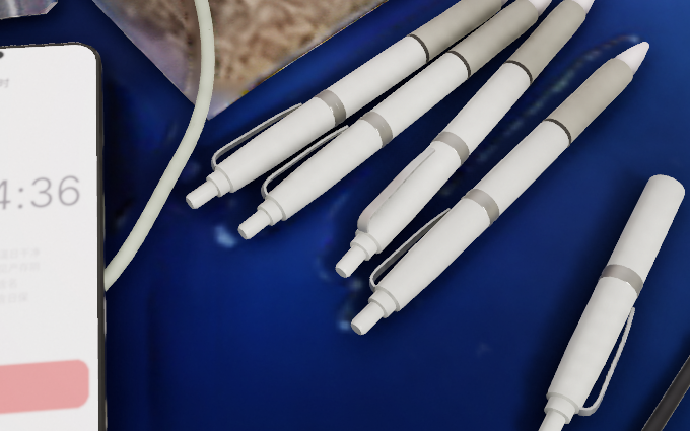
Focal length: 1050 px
How much distance separates the camera from the spot at pixel (4, 63)?
33.3 centimetres
Is the spot at pixel (438, 244) less than 22 centimetres from the camera?
no
Can you estimate how far the spot at pixel (493, 31) is from the spot at pixel (137, 0)?
12.3 centimetres
How far is the spot at pixel (540, 147) from me, looking through this camera?
33.3 centimetres
How far from the camera would you say the spot at pixel (25, 170) is?
31.5 centimetres
How far off is the spot at pixel (265, 127) from whoever took this picture?
33.3 centimetres
How far away does the spot at pixel (137, 0) sit from the point where this was shot?
35.6 centimetres
Tell me the distance from the camera to the spot at pixel (493, 31).
35.5 centimetres
